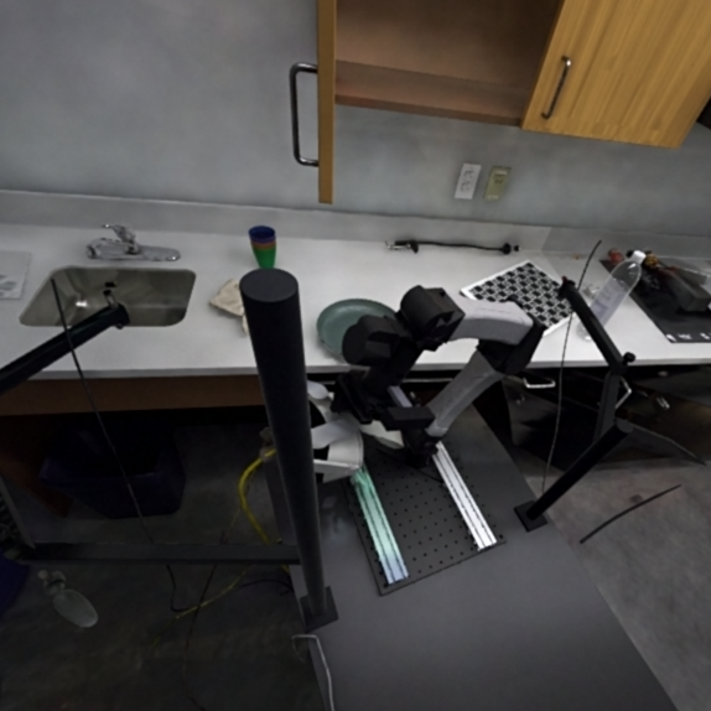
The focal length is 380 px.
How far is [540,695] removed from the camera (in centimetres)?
59.8

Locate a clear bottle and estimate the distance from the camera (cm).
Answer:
(611,292), 103.6 cm

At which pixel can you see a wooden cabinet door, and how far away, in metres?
(323,29), 0.431 metres

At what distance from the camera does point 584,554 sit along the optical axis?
4.905ft

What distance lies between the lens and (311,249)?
1.406 metres

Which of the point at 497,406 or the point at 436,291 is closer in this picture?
the point at 436,291

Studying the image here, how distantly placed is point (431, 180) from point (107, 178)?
3.280ft

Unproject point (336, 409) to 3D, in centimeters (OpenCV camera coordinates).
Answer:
(-2.9, 9.9, 68.2)

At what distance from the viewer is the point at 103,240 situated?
109.3 cm

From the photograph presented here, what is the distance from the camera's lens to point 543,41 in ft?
3.553

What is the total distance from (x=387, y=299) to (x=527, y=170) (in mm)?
684

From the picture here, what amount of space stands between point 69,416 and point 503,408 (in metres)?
1.969

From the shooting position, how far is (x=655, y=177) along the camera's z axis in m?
1.369

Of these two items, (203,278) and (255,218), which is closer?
(203,278)

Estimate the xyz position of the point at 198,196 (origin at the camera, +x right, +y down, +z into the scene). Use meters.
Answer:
(-0.484, -0.497, 1.341)

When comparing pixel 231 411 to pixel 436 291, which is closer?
pixel 436 291

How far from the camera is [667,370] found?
1.212m

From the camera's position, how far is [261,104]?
1174 mm

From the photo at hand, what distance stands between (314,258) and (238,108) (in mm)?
443
